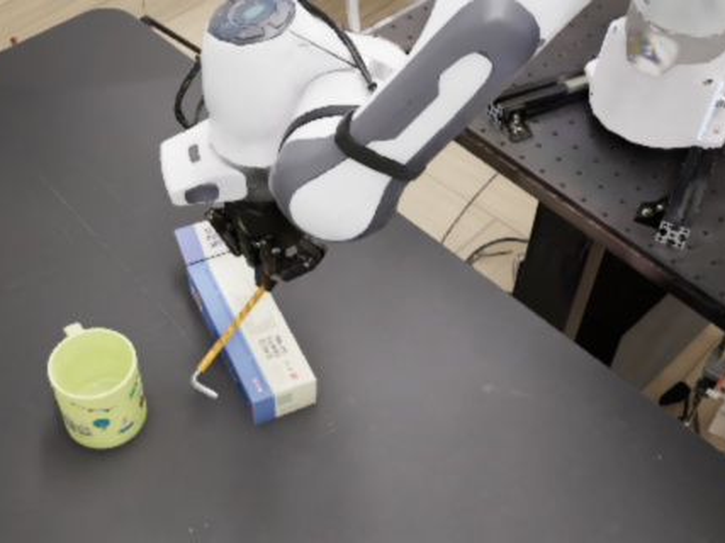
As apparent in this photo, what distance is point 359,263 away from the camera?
48.48 inches

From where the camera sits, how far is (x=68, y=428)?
3.433 ft

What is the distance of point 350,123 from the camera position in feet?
2.39

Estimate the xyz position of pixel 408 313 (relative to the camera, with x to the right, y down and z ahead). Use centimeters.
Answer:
(5.3, 4.8, 118.5)

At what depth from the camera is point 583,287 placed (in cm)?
131.6

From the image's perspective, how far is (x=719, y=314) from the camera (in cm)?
104.9

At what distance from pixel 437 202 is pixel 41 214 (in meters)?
1.25

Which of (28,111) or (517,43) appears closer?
(517,43)

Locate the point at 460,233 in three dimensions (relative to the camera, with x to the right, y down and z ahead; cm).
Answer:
(22.4, -8.7, 231.2)

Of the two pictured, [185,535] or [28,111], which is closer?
[185,535]

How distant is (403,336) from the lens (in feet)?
3.81

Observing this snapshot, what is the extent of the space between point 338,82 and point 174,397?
0.46 m

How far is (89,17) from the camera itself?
152.9cm

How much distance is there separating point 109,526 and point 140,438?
10.1 cm

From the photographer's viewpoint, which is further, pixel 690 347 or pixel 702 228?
pixel 690 347

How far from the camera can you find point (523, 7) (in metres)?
0.65

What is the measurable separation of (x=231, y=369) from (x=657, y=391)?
121.1 cm

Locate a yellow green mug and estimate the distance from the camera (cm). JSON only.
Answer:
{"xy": [99, 387], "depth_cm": 109.1}
